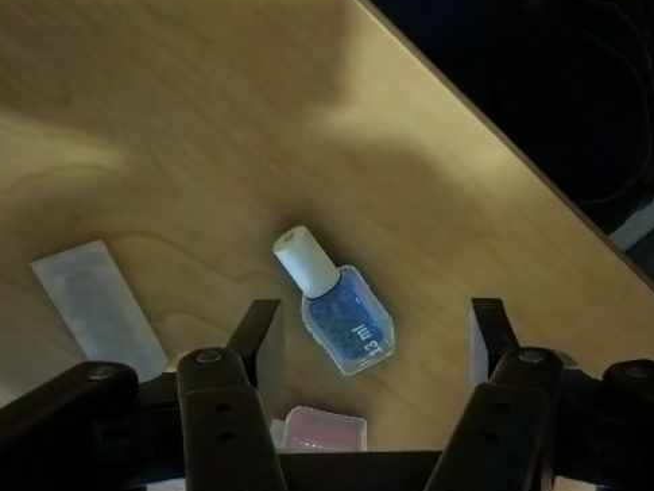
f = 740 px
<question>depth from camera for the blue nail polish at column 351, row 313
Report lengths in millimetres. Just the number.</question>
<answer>323</answer>
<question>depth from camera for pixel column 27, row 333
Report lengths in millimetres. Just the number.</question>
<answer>366</answer>
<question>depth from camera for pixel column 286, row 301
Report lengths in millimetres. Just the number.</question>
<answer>354</answer>
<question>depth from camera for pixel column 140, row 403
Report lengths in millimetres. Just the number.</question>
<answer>140</answer>
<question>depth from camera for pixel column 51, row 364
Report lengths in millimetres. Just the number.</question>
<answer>375</answer>
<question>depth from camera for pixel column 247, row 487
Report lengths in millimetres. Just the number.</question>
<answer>94</answer>
